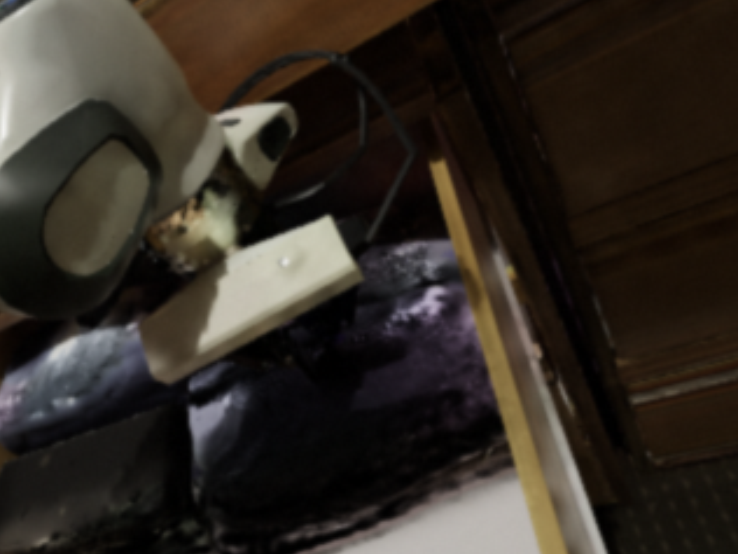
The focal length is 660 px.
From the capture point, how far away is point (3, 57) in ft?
0.95

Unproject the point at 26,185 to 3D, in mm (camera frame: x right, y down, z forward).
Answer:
(-154, -42, 274)

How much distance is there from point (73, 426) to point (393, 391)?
0.38 meters

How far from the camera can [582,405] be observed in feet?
2.88

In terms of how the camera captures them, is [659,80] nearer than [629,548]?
Yes

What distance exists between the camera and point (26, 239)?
0.27 metres

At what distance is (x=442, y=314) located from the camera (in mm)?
597

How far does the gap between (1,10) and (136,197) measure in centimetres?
11.1

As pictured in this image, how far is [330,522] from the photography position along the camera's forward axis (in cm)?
54.7

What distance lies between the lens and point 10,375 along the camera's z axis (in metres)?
0.73

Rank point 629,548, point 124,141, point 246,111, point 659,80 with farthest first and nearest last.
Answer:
point 629,548
point 659,80
point 246,111
point 124,141

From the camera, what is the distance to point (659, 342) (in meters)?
0.88

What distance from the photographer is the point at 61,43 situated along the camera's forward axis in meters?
0.30

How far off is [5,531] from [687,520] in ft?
2.93

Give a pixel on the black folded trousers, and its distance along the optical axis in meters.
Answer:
(87,489), 0.599 meters

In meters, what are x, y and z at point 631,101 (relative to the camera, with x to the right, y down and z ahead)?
(0.198, -0.139, 0.649)

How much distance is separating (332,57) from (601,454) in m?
0.71
